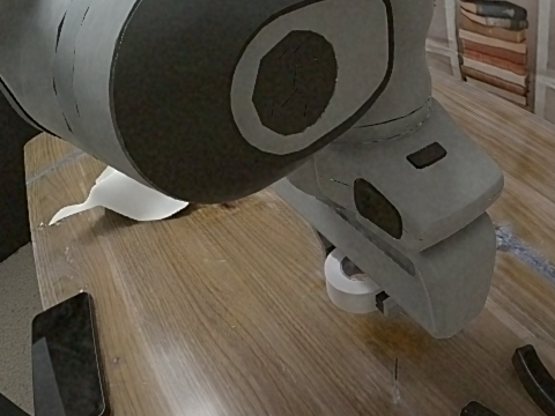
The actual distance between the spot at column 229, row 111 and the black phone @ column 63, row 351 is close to thirty-nine centimetres.
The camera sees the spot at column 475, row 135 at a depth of fifty-seven centimetres.
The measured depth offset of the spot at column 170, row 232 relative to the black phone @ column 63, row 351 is twelve centimetres.
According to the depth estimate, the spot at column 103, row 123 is twelve centimetres from the camera.
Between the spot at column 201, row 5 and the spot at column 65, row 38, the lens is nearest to the spot at column 201, row 5.
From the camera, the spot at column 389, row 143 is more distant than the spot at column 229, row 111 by nine centimetres.
